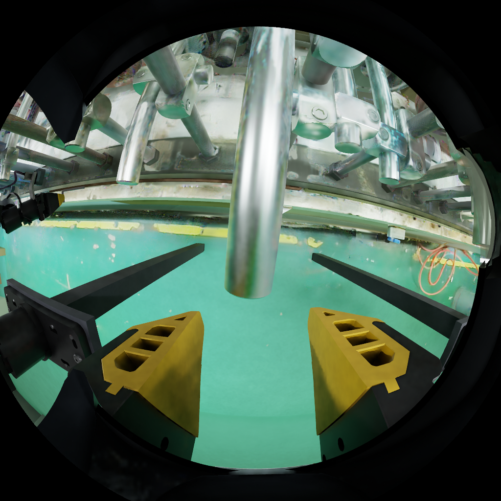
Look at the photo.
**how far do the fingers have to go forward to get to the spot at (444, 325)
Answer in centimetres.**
5.7 centimetres.

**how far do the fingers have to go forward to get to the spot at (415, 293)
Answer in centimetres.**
17.9 centimetres.

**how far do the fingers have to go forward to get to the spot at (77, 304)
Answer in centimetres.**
4.7 centimetres.

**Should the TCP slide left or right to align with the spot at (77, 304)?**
Left.

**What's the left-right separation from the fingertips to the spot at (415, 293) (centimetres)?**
Right 37.3 centimetres.

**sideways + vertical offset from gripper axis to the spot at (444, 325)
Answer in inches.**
Right 13.7 inches; down 5.4 inches.

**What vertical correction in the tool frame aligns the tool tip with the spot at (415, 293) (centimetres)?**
Down 15.4 centimetres.

